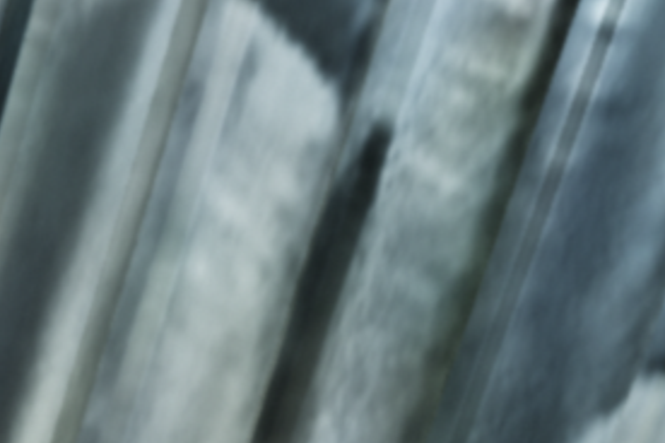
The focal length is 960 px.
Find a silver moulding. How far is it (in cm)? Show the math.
Pixel: (246, 196)
Edges: (111, 325), (272, 375)
Size in pixels = √((272 - 111)² + (375 - 325)²) = 169 px
Real size ≈ 2.4 cm
Depth = focal length · real size / size in pixels = 960 · 2.4 / 169 = 13.6 cm
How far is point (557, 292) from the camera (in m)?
0.129
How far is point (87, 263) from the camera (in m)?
0.132
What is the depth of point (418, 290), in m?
0.128
